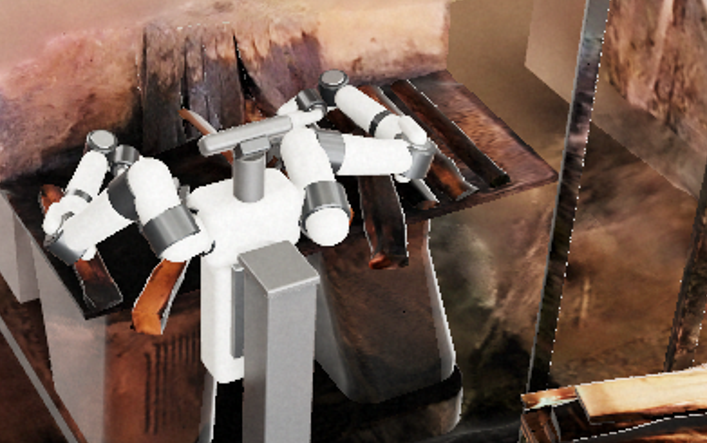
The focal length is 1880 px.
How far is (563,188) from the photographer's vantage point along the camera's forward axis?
4.19 metres

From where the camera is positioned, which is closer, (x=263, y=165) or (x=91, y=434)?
(x=263, y=165)

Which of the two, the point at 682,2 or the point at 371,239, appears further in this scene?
the point at 682,2

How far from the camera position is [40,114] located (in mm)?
4231

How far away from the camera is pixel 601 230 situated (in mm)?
5626

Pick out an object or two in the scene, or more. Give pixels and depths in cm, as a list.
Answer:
- wooden slab [377, 216]: 413.1 cm
- pale plank [688, 391]: 445.3 cm

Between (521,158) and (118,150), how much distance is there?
1.07 m

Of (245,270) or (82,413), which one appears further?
(82,413)

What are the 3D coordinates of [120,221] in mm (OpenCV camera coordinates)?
(-432, 0, 3466)

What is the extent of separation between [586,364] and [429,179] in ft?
3.39

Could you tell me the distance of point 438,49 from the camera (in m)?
4.73

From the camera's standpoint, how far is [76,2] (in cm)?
412.2

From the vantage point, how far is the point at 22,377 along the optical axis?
192.18 inches

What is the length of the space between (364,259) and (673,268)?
152.7 cm

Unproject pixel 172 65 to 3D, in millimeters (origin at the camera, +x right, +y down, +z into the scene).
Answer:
(-415, -357, 4305)

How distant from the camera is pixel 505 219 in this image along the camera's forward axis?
5662 mm

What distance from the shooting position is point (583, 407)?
4.42m

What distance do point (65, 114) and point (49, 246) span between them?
2.468 feet
